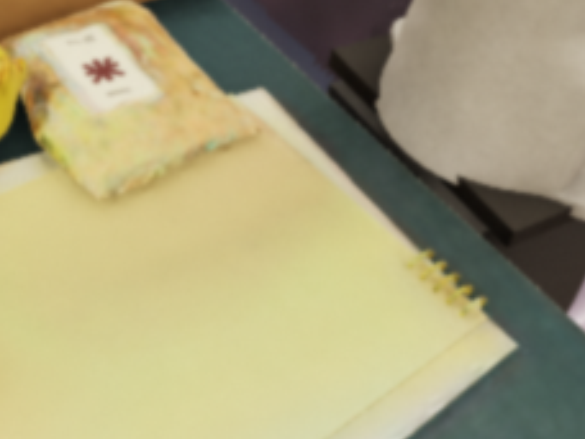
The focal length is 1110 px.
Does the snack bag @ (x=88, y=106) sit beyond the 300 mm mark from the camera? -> yes
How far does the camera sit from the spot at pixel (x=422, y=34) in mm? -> 615 mm
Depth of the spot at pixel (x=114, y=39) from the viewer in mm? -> 627 mm
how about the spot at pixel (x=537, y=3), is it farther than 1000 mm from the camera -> no
